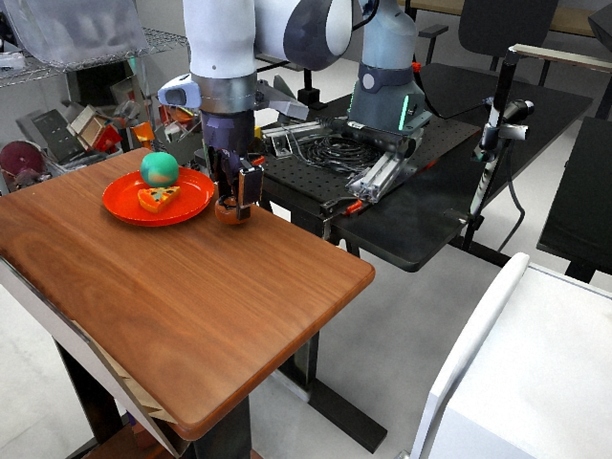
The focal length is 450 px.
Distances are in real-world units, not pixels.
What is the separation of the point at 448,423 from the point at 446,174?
71.4 cm

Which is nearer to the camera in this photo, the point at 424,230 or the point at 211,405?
the point at 211,405

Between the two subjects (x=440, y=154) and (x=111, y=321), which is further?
(x=440, y=154)

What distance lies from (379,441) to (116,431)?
27.06 inches

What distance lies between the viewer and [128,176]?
814mm

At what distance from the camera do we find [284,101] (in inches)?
24.38

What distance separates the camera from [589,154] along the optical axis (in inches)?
43.21

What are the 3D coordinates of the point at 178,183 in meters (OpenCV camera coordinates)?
(-0.238, -0.086, 0.833)

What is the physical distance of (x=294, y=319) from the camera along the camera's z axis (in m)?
0.57

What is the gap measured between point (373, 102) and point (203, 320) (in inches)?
25.50

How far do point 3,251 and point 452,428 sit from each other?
652 mm

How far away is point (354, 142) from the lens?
1.04 metres

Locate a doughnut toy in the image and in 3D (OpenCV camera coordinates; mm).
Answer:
[222, 205], at (-132, -38, 705)

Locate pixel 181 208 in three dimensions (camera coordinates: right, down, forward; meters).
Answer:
(-0.212, -0.035, 0.760)

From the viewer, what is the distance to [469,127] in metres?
1.22

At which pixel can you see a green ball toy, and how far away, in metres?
(155, 167), 0.774 metres

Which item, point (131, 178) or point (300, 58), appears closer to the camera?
point (300, 58)

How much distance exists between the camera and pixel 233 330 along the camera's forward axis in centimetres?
54.9

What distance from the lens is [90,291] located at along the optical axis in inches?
23.47

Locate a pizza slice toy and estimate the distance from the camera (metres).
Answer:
[156, 197], 0.753 metres
